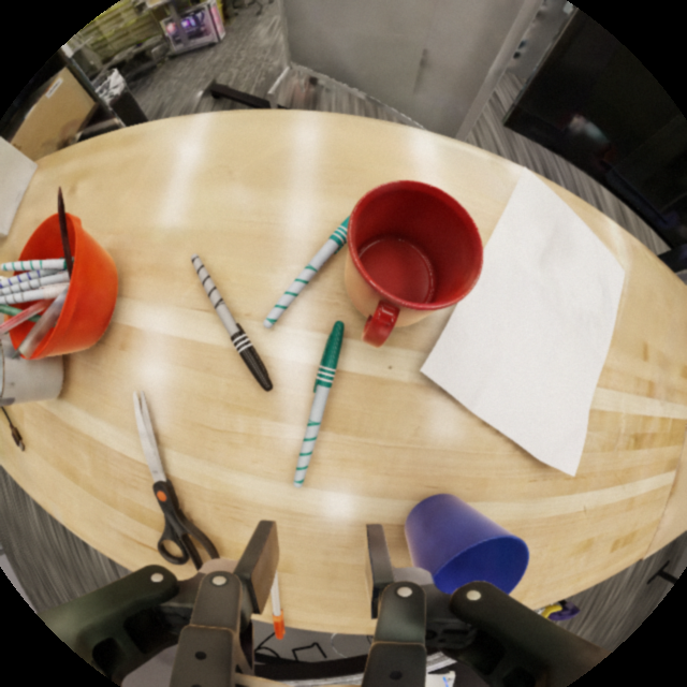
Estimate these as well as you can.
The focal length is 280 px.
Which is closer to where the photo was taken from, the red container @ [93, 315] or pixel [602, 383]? The red container @ [93, 315]
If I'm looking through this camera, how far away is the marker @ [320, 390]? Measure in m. Approx. 0.214 meters
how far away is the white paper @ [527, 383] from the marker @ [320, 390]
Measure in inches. Approx. 7.5 inches
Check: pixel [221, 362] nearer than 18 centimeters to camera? No
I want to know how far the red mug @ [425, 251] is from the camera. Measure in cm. Approx. 22.8 centimeters
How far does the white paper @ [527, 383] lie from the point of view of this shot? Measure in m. Approx. 0.224 meters
